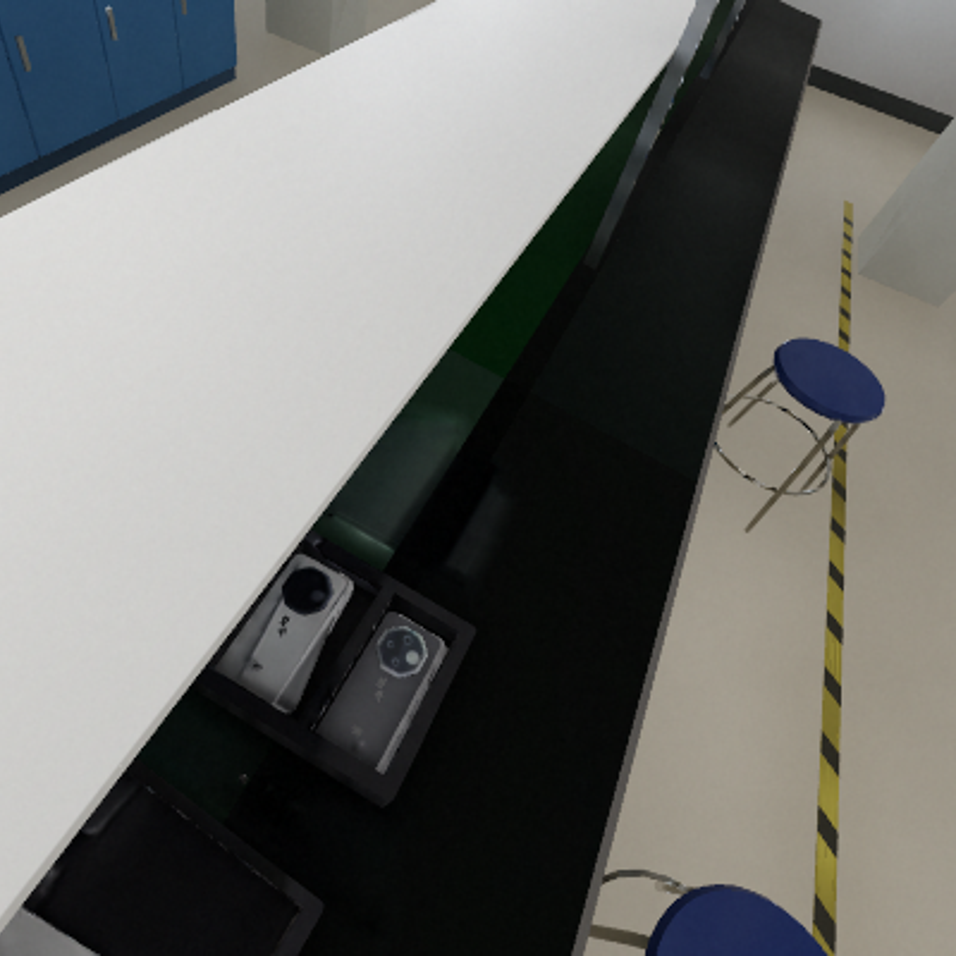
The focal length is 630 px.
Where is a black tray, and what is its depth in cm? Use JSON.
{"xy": [388, 593], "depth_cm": 75.6}
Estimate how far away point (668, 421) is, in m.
1.12
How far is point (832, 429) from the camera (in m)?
1.66
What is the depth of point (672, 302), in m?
1.35
